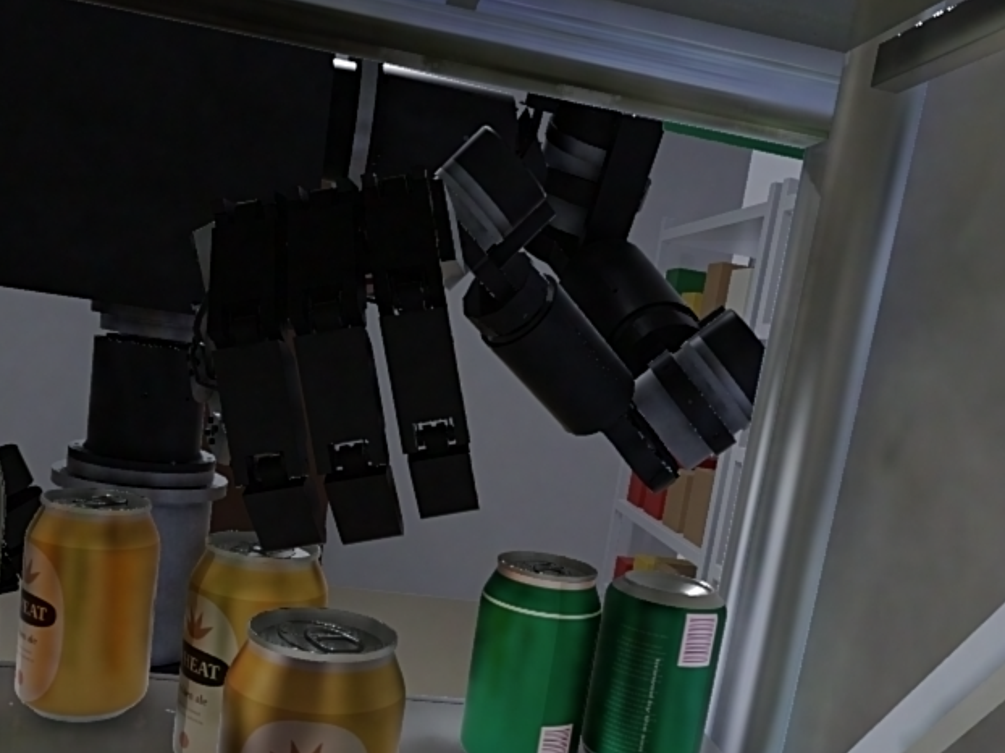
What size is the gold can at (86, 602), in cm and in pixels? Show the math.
True size ~ 12.2 cm
Opposite edges: (77, 722), (96, 489)
Apparent size = sqrt((96 - 77)**2 + (722 - 489)**2) = 234 px
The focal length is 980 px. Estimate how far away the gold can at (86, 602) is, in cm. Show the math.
Distance = focal length * true size / apparent size = 980 * 12.2 / 234 = 51.1 cm
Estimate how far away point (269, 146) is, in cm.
93.8
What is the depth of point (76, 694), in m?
0.499
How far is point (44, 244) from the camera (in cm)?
90.4
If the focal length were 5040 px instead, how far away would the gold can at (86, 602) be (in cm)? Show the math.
Distance = focal length * true size / apparent size = 5040 * 12.2 / 234 = 262.8 cm
